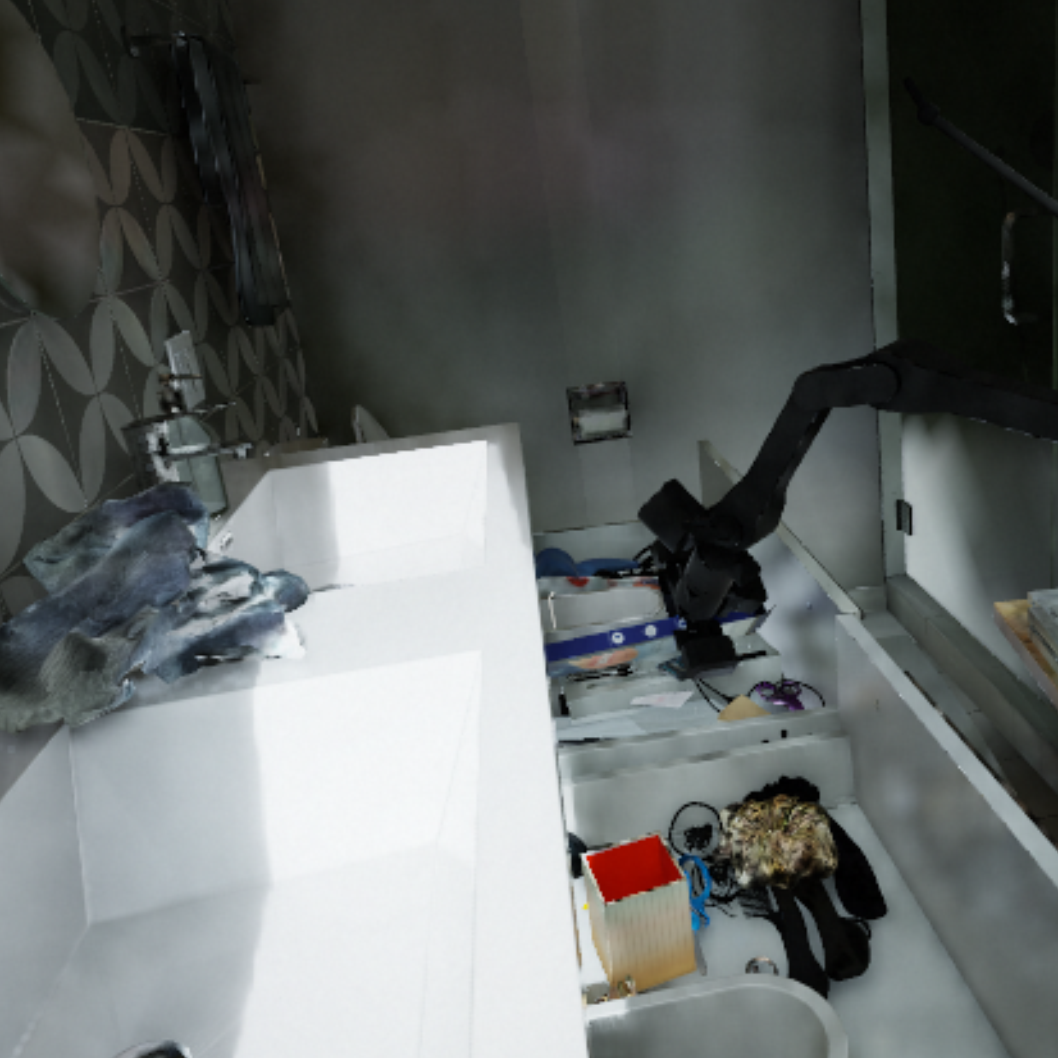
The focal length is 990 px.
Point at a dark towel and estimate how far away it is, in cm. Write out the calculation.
Pixel: (224, 137)
Edges: (200, 36), (264, 325)
Size in pixels = √((264 − 200)² + (325 − 36)²) = 296 px
True size ≈ 48.2 cm
Depth = focal length × true size ÷ size in pixels = 990 × 48.2 ÷ 296 = 161.2 cm
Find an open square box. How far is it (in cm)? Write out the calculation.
Pixel: (634, 923)
Edges: (589, 919), (689, 905)
Size in pixels = √((689 − 589)² + (919 − 905)²) = 101 px
True size ≈ 8.7 cm
Depth = focal length × true size ÷ size in pixels = 990 × 8.7 ÷ 101 = 85.3 cm
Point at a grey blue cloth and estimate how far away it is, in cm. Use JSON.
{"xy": [162, 575], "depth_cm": 82.7}
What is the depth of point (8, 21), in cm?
108.9
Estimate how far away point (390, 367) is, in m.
2.454
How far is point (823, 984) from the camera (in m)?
0.780
